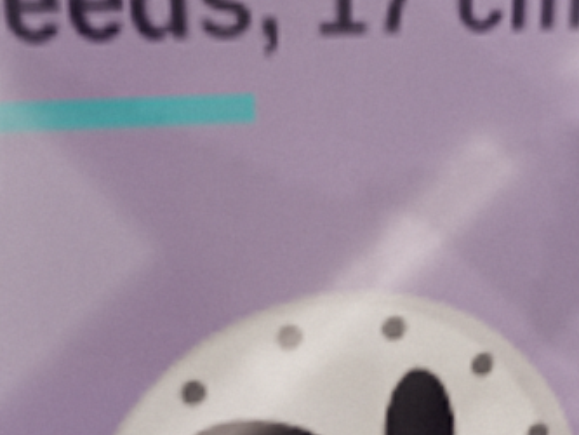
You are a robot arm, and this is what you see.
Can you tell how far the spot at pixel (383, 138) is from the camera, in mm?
68
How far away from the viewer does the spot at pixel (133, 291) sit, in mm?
66
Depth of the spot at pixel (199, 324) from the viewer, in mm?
67
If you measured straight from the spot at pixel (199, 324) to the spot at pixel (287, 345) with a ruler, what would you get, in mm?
8
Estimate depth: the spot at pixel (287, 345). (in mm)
69
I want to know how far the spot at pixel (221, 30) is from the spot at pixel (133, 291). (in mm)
21
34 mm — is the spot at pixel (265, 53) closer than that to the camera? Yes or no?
No.
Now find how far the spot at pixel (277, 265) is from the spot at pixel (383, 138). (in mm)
13
